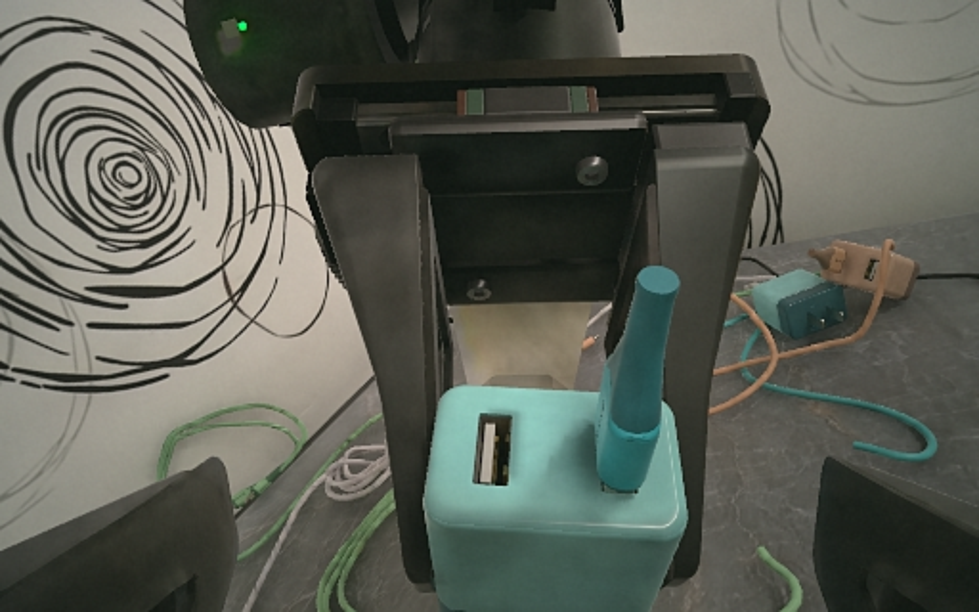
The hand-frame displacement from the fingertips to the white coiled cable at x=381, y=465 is 7.3cm to the left, 20.9cm down and 29.4cm forward.
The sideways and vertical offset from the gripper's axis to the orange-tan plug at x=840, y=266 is 21.3cm to the right and 8.8cm down.
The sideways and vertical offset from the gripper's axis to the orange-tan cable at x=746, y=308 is 14.2cm to the right and 9.8cm down.
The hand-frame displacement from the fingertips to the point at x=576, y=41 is 1.6cm to the right, 5.2cm up and 10.4cm forward.
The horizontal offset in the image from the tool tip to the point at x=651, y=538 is 1.9cm to the right.
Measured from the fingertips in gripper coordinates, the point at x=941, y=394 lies 22.5cm to the right, 12.1cm down and 23.3cm forward.
